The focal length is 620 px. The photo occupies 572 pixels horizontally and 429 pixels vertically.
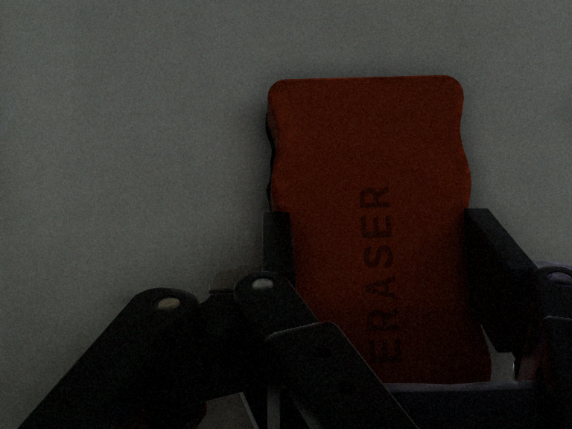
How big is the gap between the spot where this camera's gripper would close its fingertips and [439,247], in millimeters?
19

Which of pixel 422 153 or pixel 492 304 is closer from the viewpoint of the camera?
pixel 492 304

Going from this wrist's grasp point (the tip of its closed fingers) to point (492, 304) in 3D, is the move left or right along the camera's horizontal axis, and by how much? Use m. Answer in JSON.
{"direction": "right", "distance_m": 0.024}

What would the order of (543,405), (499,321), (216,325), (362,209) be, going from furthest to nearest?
(362,209)
(499,321)
(216,325)
(543,405)

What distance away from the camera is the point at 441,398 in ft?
0.319

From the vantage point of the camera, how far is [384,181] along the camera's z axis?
0.546 feet

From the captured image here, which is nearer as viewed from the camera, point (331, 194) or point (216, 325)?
point (216, 325)

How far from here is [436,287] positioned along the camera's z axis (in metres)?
0.161

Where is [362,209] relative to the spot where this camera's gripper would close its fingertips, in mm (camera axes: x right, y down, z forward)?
(-4, -8, -9)

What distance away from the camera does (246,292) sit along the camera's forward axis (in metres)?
0.121

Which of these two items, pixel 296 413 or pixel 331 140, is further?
pixel 331 140

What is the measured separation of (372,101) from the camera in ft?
0.560

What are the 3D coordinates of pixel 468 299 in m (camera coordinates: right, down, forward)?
(0.048, 0.022, 0.161)

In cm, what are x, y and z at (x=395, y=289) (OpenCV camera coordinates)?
(2.9, 2.0, 16.1)

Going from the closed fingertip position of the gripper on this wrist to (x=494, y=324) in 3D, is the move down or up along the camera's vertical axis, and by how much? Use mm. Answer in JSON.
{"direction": "down", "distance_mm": 19}

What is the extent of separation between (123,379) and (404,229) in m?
0.091

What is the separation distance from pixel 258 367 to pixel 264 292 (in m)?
0.016

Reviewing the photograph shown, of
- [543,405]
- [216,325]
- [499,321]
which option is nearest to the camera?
[543,405]

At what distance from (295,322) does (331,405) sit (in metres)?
0.027

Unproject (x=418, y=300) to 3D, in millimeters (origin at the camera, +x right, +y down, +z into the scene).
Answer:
(34, 22, 161)

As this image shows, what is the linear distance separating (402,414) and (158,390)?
56mm

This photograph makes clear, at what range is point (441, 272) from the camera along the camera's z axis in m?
0.162

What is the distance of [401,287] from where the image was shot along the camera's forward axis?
16.1cm

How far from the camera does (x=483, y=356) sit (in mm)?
159

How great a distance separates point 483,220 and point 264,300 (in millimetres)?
69

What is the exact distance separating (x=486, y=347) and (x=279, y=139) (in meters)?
0.077

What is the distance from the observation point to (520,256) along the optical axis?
140mm
